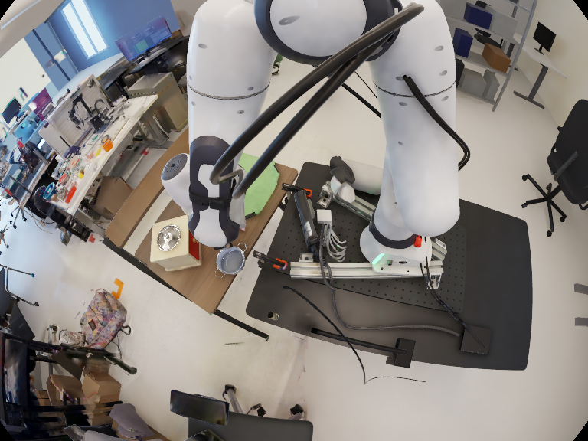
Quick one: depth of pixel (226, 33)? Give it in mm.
183
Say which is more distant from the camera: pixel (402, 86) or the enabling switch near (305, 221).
enabling switch near (305, 221)
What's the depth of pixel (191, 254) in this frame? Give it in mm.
756
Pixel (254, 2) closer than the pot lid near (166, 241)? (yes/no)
Yes.
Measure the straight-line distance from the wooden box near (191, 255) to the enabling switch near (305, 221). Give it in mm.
389
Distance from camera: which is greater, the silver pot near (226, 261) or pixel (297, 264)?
silver pot near (226, 261)
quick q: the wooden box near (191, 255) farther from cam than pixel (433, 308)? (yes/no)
Yes.
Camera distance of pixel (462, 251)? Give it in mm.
683
